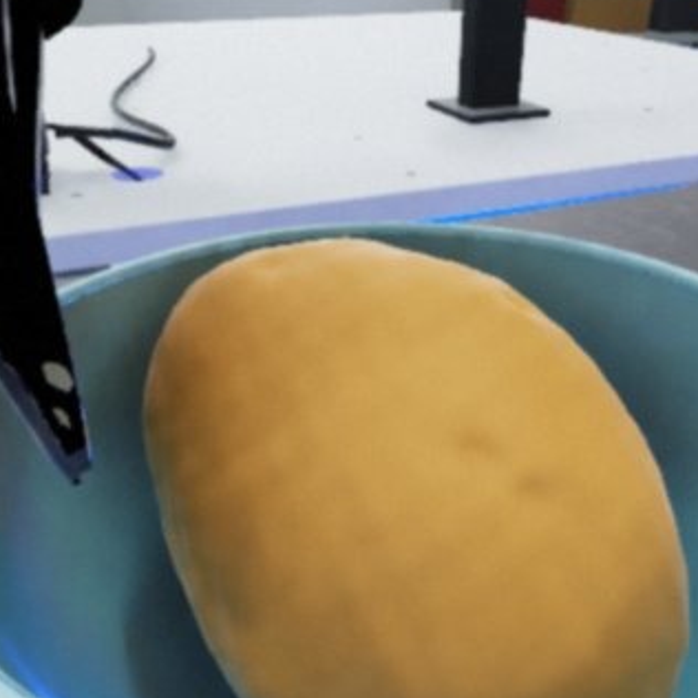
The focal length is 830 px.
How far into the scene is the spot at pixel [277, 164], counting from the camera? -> Roughly 17.0in from the viewpoint.
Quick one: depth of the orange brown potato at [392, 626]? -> It's roughly 3.1in from the lens.
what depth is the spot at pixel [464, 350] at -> Approximately 3.8in.
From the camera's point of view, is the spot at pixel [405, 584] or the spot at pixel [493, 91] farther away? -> The spot at pixel [493, 91], by depth.
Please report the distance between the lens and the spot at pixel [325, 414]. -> Close to 3.6in.
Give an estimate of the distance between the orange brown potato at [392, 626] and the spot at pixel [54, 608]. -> About 2.0in, straight-line.
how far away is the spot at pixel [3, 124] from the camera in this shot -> Somewhere near 3.2in.
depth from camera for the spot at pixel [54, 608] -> It's roughly 4.2in from the lens.
